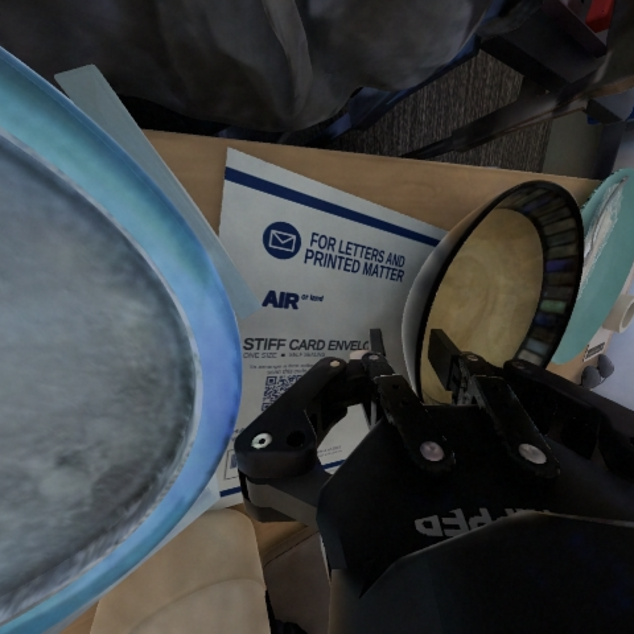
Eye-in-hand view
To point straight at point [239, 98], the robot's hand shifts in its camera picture up.
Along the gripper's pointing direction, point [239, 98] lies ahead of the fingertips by 4 cm.
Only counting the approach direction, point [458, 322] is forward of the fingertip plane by 8 cm.
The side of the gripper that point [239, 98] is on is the left.
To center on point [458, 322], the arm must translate right.
